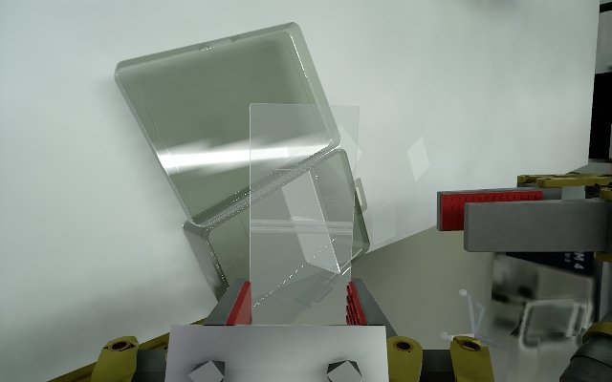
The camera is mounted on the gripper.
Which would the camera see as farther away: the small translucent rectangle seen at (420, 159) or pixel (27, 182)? small translucent rectangle seen at (420, 159)
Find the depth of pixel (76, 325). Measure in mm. 231
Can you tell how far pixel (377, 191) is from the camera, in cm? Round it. 45
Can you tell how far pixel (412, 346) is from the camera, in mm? 102
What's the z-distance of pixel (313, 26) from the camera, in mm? 354
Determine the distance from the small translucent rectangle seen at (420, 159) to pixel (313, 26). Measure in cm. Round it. 26
